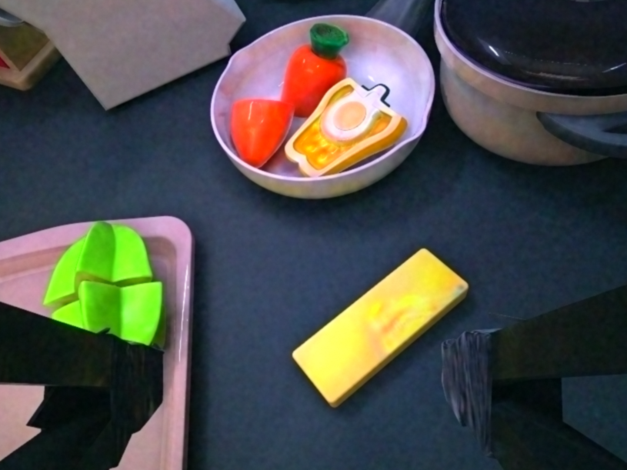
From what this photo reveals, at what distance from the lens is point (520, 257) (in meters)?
0.218

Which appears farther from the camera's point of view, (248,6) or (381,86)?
(248,6)

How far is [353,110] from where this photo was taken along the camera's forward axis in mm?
242

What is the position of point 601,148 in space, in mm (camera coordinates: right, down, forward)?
(110, -33, 186)

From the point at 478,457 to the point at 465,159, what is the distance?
0.141m

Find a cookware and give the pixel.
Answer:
(518, 131)

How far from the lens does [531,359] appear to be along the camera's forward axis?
0.081 metres

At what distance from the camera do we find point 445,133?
25.9cm

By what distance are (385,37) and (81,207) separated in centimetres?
20.1

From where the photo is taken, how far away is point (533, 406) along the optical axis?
3.77 inches

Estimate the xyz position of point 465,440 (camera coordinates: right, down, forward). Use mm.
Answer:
(58, 79, 186)

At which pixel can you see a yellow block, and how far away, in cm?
(348,354), 19.7 cm

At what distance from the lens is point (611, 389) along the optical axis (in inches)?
7.33

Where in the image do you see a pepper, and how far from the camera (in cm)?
(360, 131), 23.6 cm

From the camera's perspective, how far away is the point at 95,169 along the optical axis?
0.954ft

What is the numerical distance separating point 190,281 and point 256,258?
0.035m

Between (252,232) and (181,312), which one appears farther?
(252,232)

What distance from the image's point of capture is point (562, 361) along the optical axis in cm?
7.3

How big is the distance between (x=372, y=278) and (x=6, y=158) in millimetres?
257

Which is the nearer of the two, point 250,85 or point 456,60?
point 456,60
